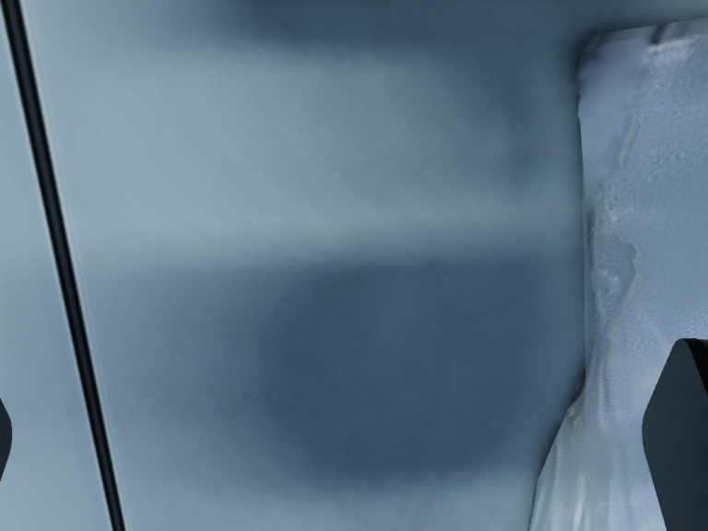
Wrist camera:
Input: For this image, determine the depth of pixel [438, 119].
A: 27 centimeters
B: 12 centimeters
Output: A
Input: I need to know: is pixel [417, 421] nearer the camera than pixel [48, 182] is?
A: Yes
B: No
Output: B
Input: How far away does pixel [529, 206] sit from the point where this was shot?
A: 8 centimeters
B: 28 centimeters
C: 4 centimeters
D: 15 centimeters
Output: B
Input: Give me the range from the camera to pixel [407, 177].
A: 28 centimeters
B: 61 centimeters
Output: A
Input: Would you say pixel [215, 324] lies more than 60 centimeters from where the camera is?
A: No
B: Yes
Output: A
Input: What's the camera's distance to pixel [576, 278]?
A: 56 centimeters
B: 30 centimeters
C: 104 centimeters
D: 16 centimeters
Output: B
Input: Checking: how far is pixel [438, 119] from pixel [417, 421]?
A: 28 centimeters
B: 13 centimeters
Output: B
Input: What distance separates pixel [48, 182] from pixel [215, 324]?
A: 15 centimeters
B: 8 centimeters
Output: B
